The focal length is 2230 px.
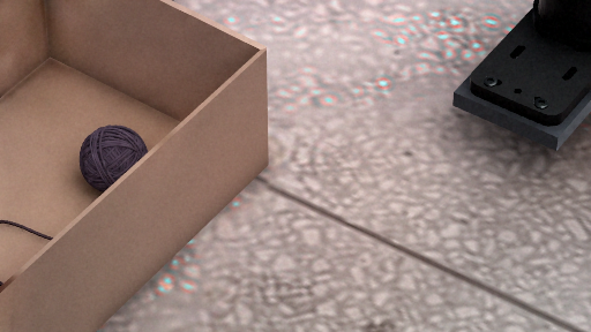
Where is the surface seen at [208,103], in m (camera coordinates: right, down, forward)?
(-0.055, -0.040, 1.402)

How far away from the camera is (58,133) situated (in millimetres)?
1532

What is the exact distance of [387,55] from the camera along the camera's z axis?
5.239 feet

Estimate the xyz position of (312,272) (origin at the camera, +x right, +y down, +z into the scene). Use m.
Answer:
(0.011, 0.069, 1.442)

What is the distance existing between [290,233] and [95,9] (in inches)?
8.25

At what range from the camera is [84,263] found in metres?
1.355

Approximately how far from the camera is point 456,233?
1.468 m

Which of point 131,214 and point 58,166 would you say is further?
point 58,166

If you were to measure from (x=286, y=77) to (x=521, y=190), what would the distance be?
19.5 cm

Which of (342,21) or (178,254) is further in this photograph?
(342,21)

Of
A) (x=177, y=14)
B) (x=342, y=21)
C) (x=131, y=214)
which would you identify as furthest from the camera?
(x=342, y=21)

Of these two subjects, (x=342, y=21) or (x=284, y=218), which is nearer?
(x=284, y=218)

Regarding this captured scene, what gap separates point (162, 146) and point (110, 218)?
0.184 feet

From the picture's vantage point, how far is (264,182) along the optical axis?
150.2 centimetres

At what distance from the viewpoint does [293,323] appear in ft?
4.627

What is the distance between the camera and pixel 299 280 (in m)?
1.437

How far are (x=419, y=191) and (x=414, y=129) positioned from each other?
2.42 inches

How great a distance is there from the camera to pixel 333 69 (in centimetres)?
158.6

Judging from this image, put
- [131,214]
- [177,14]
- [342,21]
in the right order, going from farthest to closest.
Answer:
[342,21]
[177,14]
[131,214]

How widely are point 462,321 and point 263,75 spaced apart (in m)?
0.206

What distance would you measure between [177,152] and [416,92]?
0.239 m

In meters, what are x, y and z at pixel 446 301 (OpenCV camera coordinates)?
(0.096, 0.087, 1.424)

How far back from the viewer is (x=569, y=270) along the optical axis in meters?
1.445
